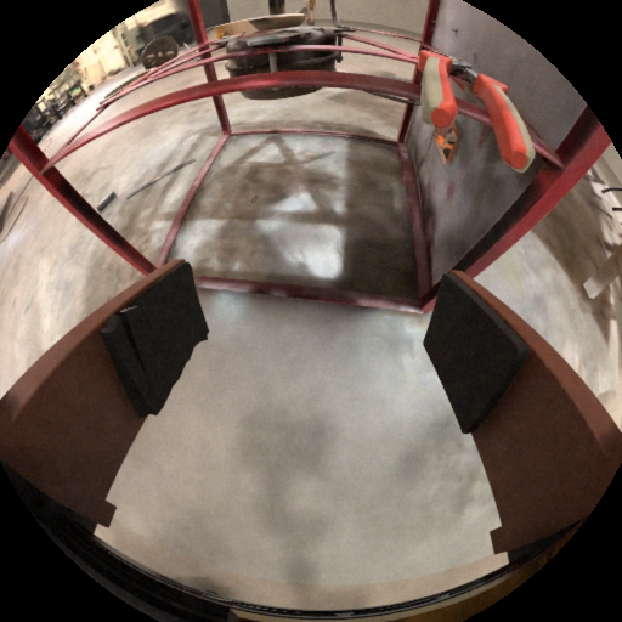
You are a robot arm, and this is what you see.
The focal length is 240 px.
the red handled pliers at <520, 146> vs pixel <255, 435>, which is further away Pixel <255, 435> is further.
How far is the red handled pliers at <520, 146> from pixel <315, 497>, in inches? approx 19.4 in
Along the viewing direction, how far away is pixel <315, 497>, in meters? Estimated at 0.332 m.
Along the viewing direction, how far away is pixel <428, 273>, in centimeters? Looks like 43.3 cm.
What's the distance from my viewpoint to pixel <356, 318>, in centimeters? Roughly 42.9 cm.
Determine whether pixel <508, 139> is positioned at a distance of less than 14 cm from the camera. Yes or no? yes
